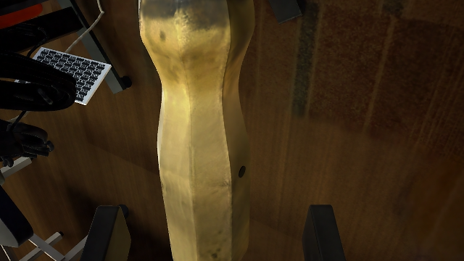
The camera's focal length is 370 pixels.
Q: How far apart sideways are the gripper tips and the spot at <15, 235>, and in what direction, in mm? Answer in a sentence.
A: Lining my fingers up with the spot at <15, 235> takes a sideways move of 176 mm to the left.
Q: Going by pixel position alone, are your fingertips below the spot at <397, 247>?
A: No.
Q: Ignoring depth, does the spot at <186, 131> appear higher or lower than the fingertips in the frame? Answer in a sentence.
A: In the frame, the spot at <186, 131> appears higher than the fingertips.
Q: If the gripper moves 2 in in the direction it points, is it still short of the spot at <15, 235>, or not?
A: yes
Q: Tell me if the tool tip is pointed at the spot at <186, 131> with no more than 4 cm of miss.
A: yes
